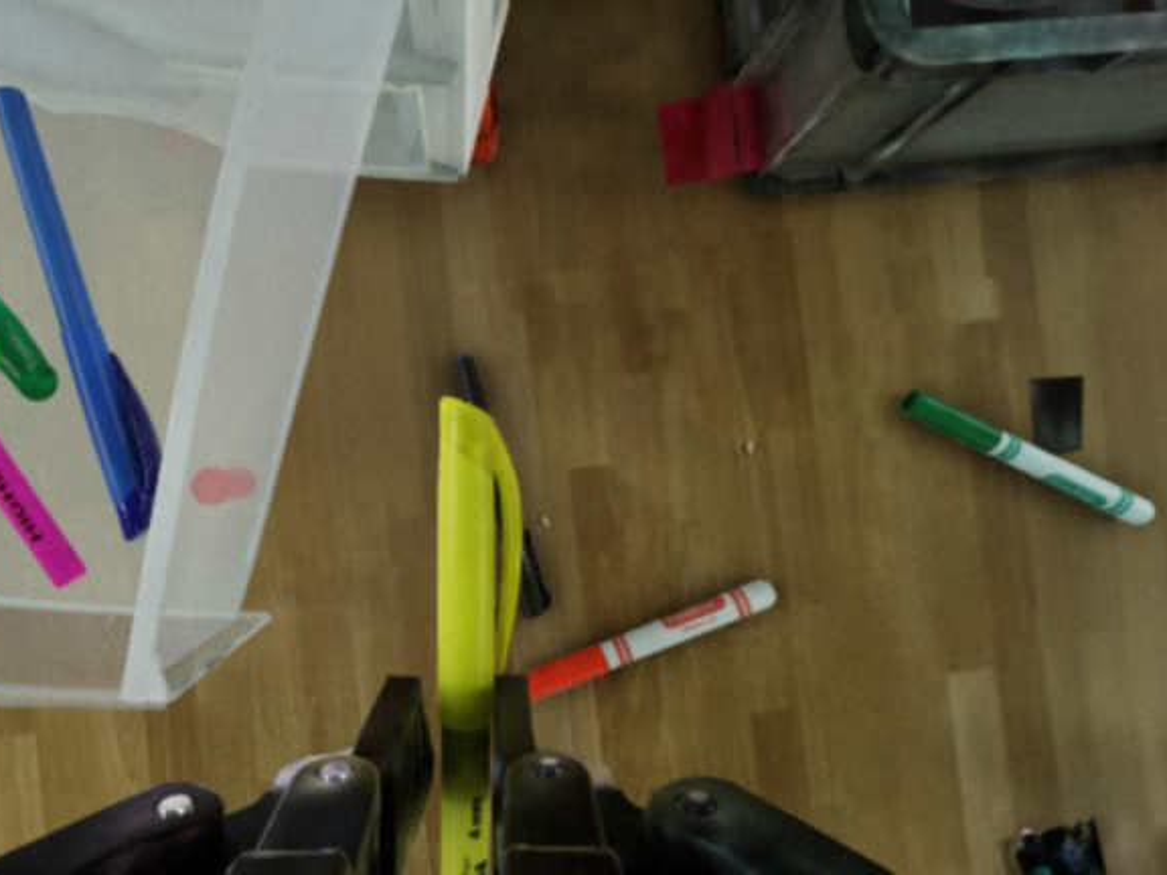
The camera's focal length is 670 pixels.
[request] Does the red tape located at (681, 122) fit in 0.12m of space side to side?
[reply] yes
[request] What depth would a depth sensor at the camera report for the red tape located at (681, 122) (m)?
[reply] 0.354m
